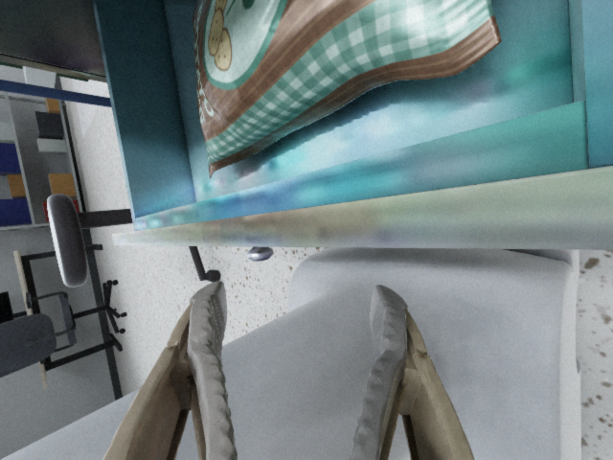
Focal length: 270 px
The scene depth at the surface at x=88, y=450 is 13.2 cm.
The scene depth at the surface at x=542, y=149 is 7.6 cm.
The scene depth at the surface at x=172, y=293 is 169.1 cm.
The scene depth at the surface at x=492, y=363 is 25.1 cm.
The scene depth at the surface at x=468, y=143 is 8.8 cm.
